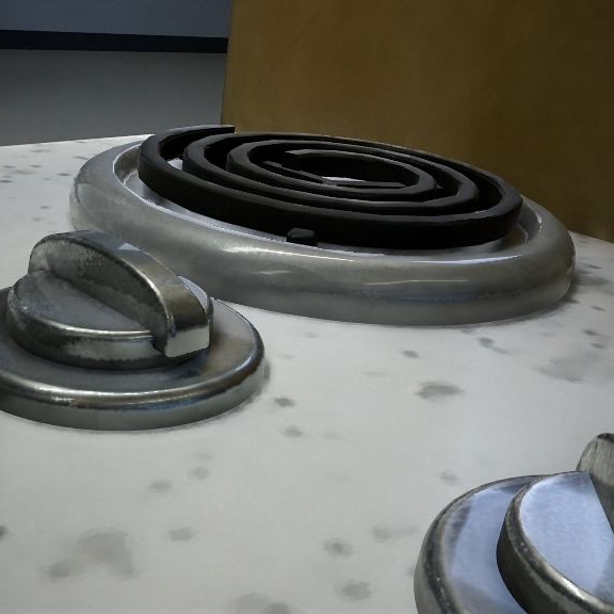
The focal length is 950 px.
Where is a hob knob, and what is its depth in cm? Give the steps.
Location: (62, 303)
Opposite edges: (14, 284), (212, 324)
Apparent size = sqrt((212 - 14)^2 + (324 - 284)^2) = 202 px
Physical size: about 3.5 cm
Distance = focal length * physical size / apparent size = 950 * 3.5 / 202 = 16.5 cm
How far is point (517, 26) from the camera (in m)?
0.296
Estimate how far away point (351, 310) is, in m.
0.197
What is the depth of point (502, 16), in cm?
29.8
